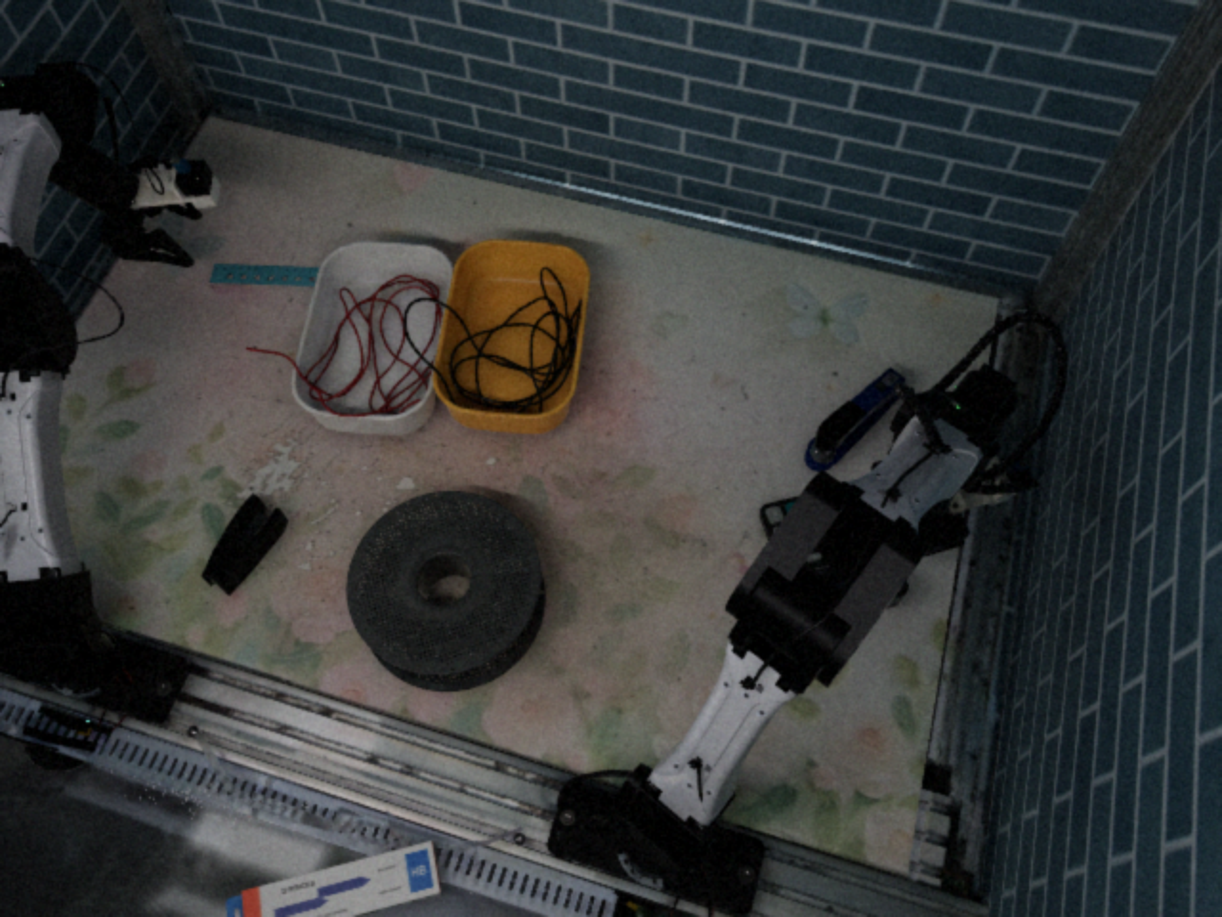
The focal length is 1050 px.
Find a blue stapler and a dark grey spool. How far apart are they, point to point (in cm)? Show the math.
Blue stapler: at (818, 457), depth ~ 118.8 cm
Dark grey spool: at (424, 564), depth ~ 108.0 cm
Gap across the image ~ 44.2 cm
Depth gap = 118.8 - 108.0 = 10.8 cm
Distance = sqrt(gap across the image**2 + depth gap**2) = sqrt(44.2**2 + 10.8**2) = 45.5 cm
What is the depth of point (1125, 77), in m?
1.031
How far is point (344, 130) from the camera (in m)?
1.460
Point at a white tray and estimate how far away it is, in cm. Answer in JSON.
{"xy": [373, 256], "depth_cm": 128.5}
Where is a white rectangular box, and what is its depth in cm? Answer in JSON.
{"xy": [415, 881], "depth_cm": 98.6}
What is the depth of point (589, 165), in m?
1.373
